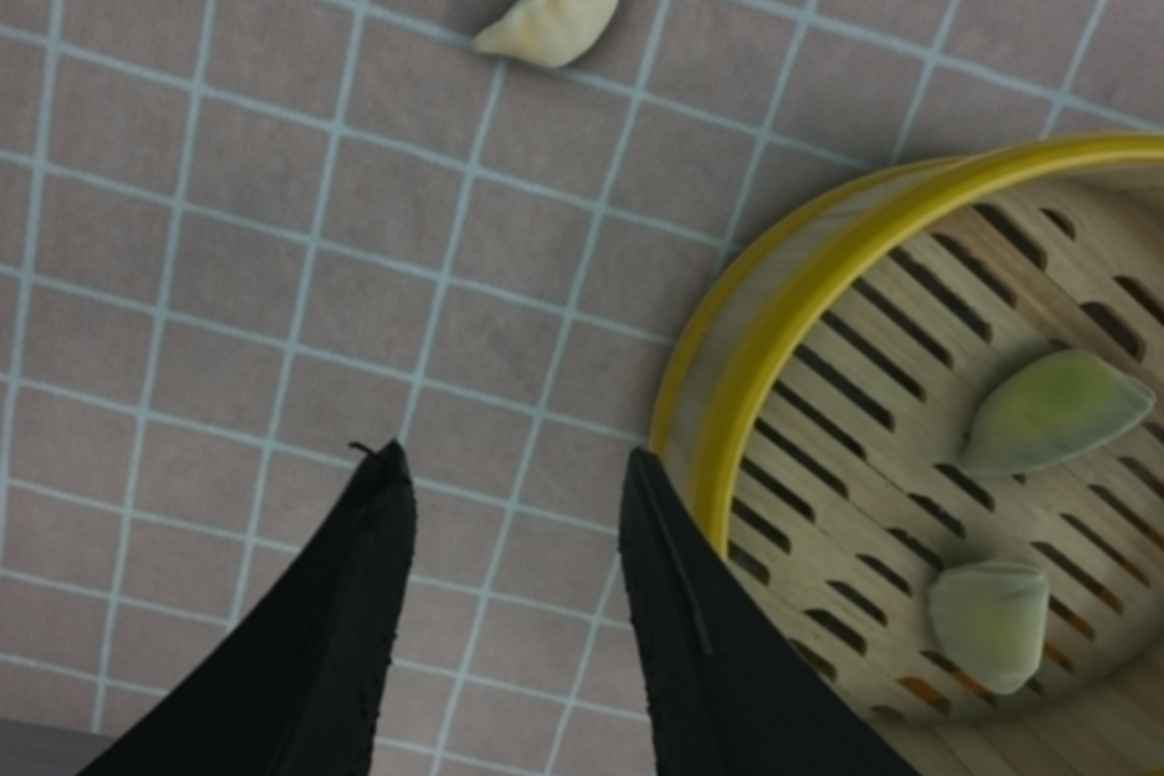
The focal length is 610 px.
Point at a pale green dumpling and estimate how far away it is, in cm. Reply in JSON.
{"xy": [1005, 440], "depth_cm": 19.7}
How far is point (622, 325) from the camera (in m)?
0.23
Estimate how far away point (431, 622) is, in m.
0.25
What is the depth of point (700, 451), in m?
0.18
